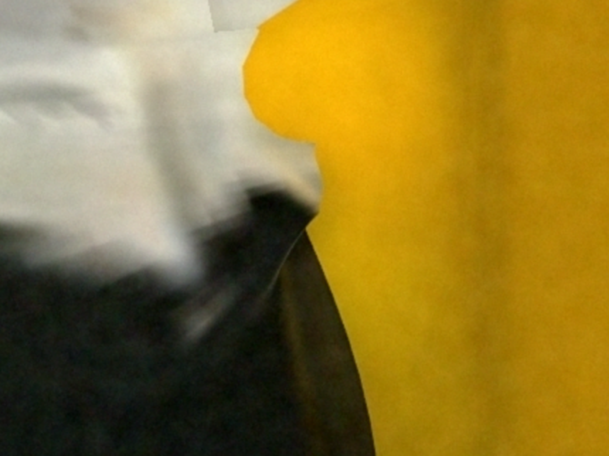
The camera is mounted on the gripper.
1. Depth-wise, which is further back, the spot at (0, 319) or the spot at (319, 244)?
The spot at (319, 244)
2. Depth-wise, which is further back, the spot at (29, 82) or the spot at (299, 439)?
The spot at (29, 82)
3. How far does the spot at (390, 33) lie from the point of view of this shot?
8.1 centimeters
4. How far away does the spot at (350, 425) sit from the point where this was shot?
6.9 centimeters
